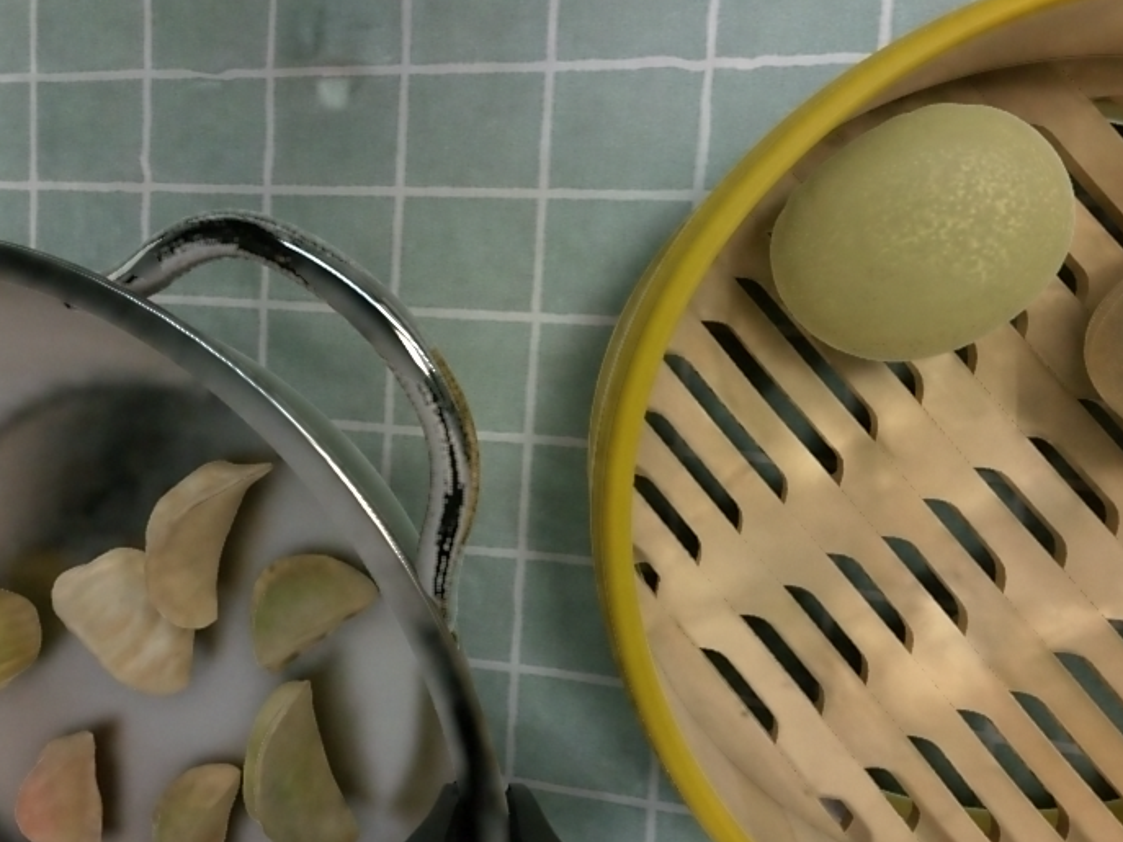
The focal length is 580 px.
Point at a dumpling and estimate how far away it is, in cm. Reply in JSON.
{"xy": [192, 568], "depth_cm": 18.3}
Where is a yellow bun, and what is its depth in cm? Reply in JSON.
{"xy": [986, 223], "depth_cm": 10.6}
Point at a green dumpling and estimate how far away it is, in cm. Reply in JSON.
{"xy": [306, 815], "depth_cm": 18.2}
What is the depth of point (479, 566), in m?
0.196
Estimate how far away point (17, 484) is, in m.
0.213
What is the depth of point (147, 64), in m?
0.206
